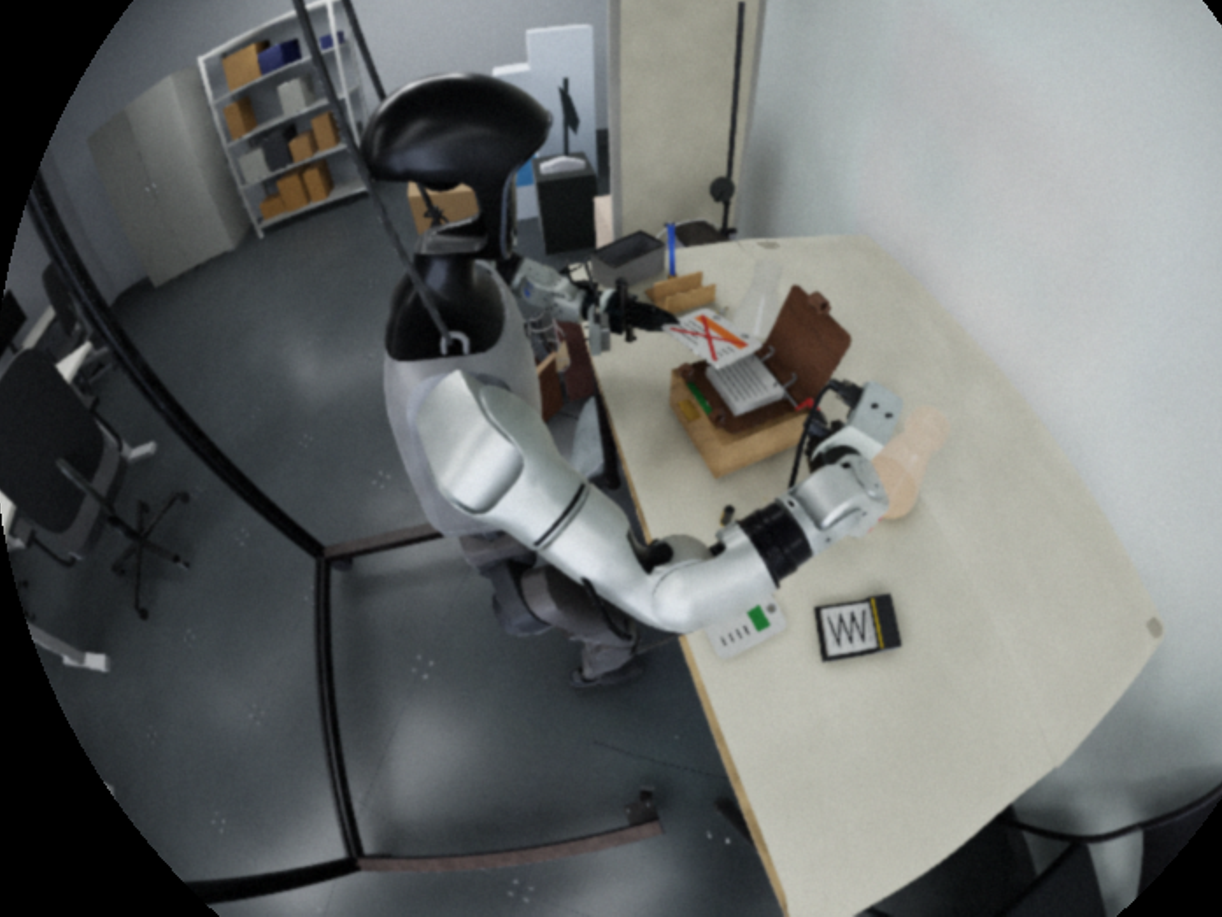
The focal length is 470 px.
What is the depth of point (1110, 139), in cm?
41.1
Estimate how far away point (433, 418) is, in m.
0.30
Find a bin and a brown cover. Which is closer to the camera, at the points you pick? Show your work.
Bin: pixel (632, 262), depth ~ 85.4 cm
Brown cover: pixel (760, 374), depth ~ 61.8 cm
Comparison: 61.8 < 85.4
Closer: brown cover
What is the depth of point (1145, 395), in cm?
48.1
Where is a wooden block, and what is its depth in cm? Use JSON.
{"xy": [700, 295], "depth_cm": 84.5}
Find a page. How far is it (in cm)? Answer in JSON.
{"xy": [726, 344], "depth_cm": 61.9}
